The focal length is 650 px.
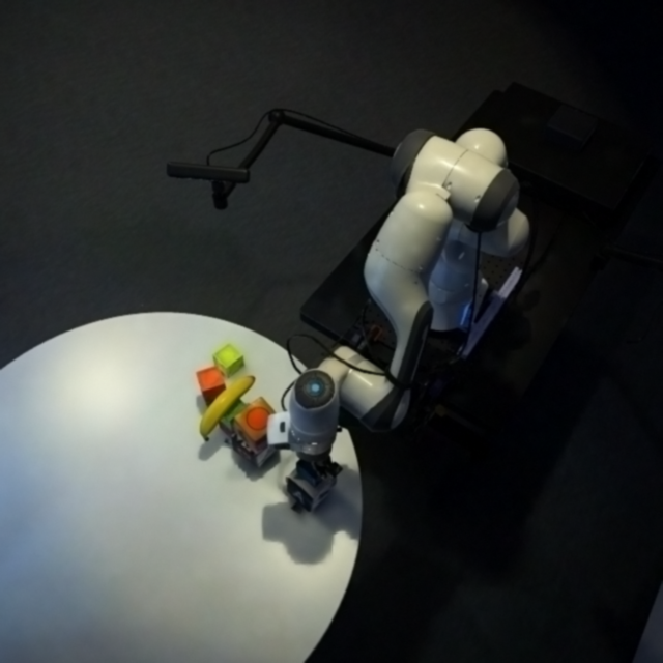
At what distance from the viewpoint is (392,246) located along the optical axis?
1021 millimetres

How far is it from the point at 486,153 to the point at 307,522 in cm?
85.4

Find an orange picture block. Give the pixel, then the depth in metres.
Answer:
(252, 414), 1.401 metres

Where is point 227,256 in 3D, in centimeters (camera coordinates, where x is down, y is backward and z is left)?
(-32.1, -279.1, 44.5)

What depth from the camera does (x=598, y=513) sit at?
87.86 inches

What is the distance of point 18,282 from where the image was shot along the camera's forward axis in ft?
8.773

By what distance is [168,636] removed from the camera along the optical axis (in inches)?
51.27

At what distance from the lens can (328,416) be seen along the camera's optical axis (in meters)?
1.109

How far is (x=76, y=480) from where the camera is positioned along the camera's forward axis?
4.824ft

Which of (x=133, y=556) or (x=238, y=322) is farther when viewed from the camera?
(x=238, y=322)

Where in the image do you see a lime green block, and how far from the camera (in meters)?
(234, 363), 1.603 meters

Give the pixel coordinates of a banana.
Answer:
(215,418)

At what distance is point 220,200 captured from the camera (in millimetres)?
1463

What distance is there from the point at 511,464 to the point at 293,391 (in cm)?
145.3

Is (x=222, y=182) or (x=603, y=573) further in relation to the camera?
(x=603, y=573)

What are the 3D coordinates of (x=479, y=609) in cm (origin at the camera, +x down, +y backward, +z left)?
(87.1, -204.6, -46.2)

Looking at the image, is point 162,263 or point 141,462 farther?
point 162,263

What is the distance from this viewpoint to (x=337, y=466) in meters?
1.287

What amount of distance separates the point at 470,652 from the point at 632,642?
0.505 m

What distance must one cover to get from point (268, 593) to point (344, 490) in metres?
0.273
